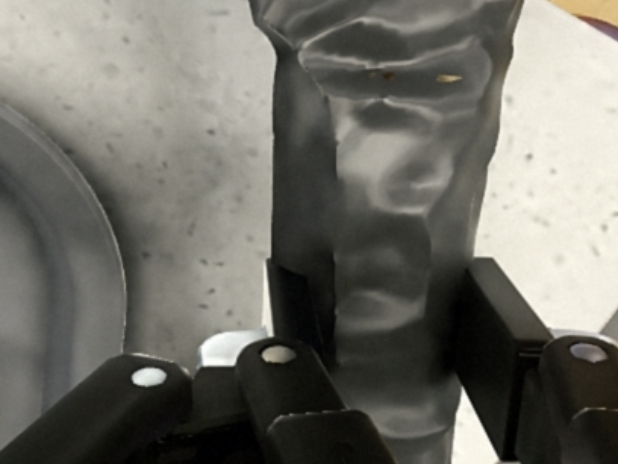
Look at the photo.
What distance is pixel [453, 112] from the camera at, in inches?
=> 5.8in
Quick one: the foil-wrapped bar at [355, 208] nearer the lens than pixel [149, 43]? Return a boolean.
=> true
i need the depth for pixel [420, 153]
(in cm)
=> 14.9cm
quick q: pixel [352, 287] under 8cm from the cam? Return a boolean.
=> false
